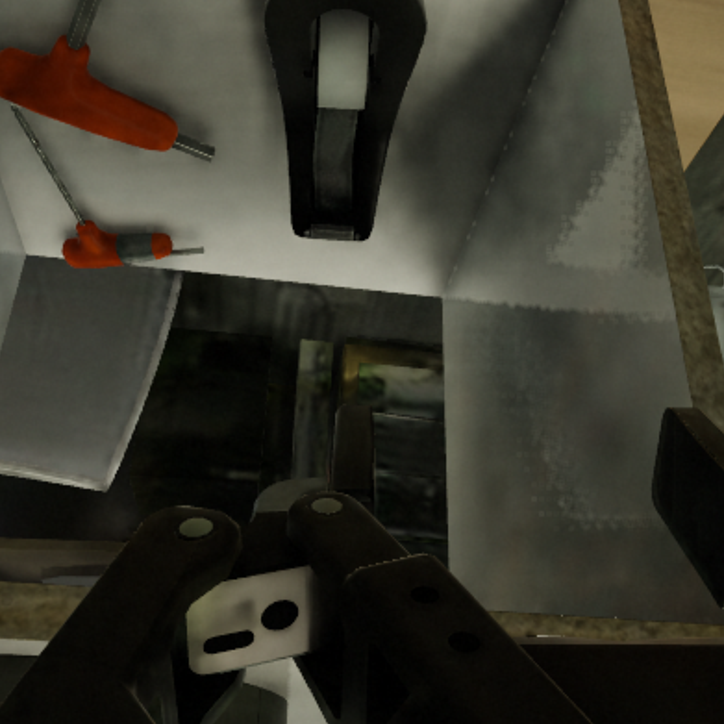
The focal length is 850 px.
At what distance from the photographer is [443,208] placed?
1.699 feet

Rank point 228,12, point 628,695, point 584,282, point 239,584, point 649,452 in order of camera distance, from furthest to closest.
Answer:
point 228,12 > point 584,282 > point 649,452 > point 239,584 > point 628,695

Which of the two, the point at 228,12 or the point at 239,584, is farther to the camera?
the point at 228,12

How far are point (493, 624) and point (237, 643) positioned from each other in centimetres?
4.3

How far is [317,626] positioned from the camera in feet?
0.400

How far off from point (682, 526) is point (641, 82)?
0.200m

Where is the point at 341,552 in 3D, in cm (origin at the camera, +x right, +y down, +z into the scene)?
(-0.3, 2.5, 11.0)

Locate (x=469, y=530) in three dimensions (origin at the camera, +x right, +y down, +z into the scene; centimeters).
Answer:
(6.0, 9.4, 47.0)

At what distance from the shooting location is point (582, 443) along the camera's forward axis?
0.318 metres

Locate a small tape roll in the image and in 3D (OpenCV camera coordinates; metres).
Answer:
[339,82], at (-0.009, -0.115, 0.350)

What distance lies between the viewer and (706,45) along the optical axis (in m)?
0.788

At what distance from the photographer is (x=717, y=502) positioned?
0.464ft

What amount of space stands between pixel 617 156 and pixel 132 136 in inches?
9.96

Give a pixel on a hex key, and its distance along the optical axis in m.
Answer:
[65,91], 0.416 m

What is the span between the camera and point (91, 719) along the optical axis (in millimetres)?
83

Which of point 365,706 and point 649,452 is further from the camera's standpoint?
point 649,452

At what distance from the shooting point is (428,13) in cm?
39.5

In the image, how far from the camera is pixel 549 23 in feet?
1.306

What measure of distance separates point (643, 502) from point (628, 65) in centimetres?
15.8
